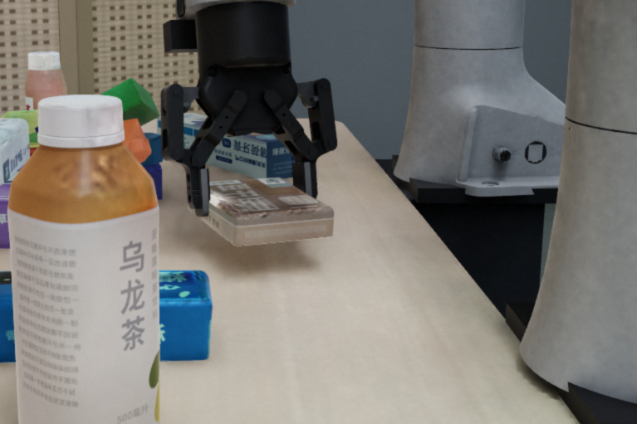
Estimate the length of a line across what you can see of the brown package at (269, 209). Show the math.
Actual span ≈ 9.5 cm
Edges: (208, 214), (331, 206)
Span in pixels = √((331 - 208)² + (214 - 206)²) = 123 px
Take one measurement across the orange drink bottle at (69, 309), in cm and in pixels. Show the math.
Actual span ≈ 6.7 cm
Edges: (13, 311), (159, 307)
Span in pixels = √((159 - 13)² + (311 - 307)²) = 146 px
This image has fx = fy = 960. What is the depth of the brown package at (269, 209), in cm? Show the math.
Distance = focal length · actual span / span in pixels = 960 · 9.5 / 123 = 74.1 cm
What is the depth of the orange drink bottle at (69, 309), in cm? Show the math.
Distance = focal length · actual span / span in pixels = 960 · 6.7 / 146 = 44.1 cm
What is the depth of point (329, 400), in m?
0.521
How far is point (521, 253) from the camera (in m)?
0.980
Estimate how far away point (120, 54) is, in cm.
182.8
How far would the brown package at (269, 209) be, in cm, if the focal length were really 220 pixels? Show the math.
Distance = focal length · actual span / span in pixels = 220 · 9.5 / 123 = 17.0 cm
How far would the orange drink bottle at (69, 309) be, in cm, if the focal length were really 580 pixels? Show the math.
Distance = focal length · actual span / span in pixels = 580 · 6.7 / 146 = 26.6 cm
